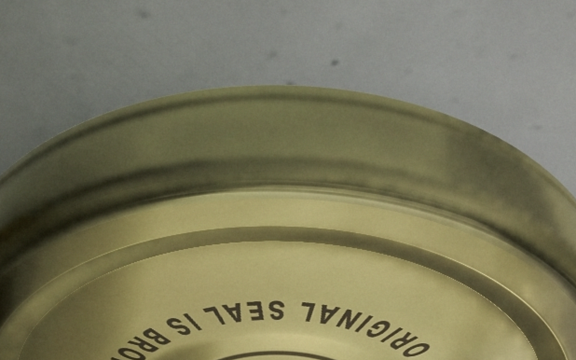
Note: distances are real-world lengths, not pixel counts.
The Euclidean distance from pixel <213, 124> to pixel <554, 54> measures 12.1 cm.
Pixel <157, 100> is at a depth of 7.3 cm.
Seen from the camera, pixel <231, 242> lies at a depth of 7.2 cm.
The distance from the camera to pixel <391, 353> is 8.2 cm.
Pixel <554, 54> is at a depth of 17.5 cm.
As the crow flies, pixel <391, 353> to pixel <157, 100> is 3.1 cm.
In the real scene, pixel <377, 262> and pixel <231, 242> are separated by 1.2 cm, point to point.
